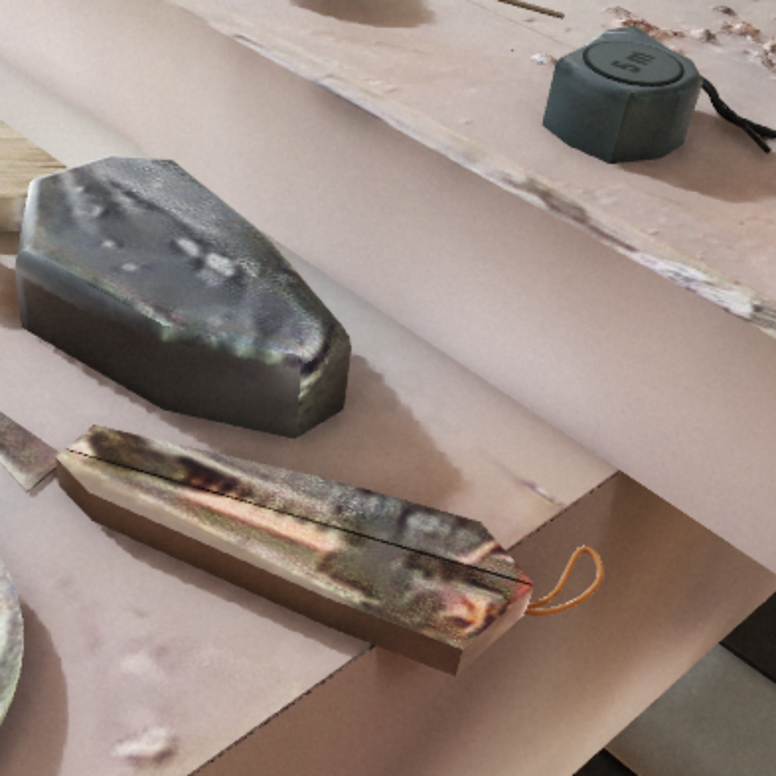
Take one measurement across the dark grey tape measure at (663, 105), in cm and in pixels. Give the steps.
Actual size ≈ 6.5 cm
Edges: (630, 161), (692, 59)
Apparent size = √((692 − 630)² + (161 − 59)²) = 119 px
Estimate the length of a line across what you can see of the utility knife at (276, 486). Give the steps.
Actual size ≈ 15.5 cm
Edges: (85, 431), (509, 554)
Apparent size = √((509 − 85)² + (554 − 431)²) = 441 px
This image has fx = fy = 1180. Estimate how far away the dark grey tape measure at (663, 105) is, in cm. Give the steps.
Distance = focal length × actual size ÷ apparent size = 1180 × 6.5 ÷ 119 = 64.5 cm
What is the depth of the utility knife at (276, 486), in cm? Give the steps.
Distance = focal length × actual size ÷ apparent size = 1180 × 15.5 ÷ 441 = 41.5 cm
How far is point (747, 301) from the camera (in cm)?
39.0
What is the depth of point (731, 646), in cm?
113.5
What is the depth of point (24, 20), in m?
0.632
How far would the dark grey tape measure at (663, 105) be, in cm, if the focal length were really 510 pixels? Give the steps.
Distance = focal length × actual size ÷ apparent size = 510 × 6.5 ÷ 119 = 27.9 cm
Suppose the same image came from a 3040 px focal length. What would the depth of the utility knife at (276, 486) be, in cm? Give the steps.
Distance = focal length × actual size ÷ apparent size = 3040 × 15.5 ÷ 441 = 106.8 cm
